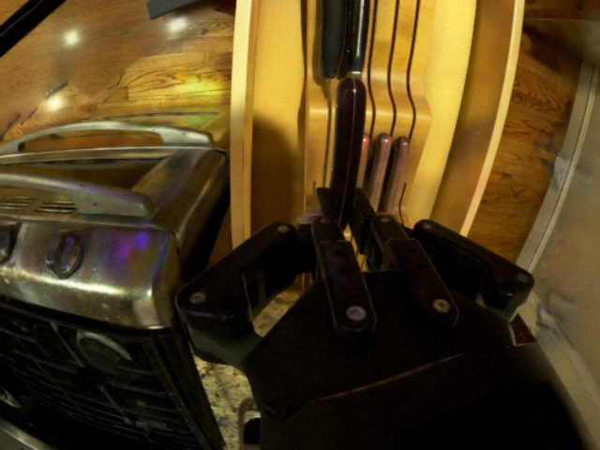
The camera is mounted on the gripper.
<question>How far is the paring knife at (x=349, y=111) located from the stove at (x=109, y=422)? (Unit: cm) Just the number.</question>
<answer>72.0</answer>
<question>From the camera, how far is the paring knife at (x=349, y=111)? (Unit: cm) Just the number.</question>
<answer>12.4</answer>
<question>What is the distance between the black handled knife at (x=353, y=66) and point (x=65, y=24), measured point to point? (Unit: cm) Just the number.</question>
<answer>135.7</answer>
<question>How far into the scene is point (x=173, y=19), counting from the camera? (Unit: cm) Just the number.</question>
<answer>83.1</answer>
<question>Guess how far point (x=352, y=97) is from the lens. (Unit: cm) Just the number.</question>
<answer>12.1</answer>
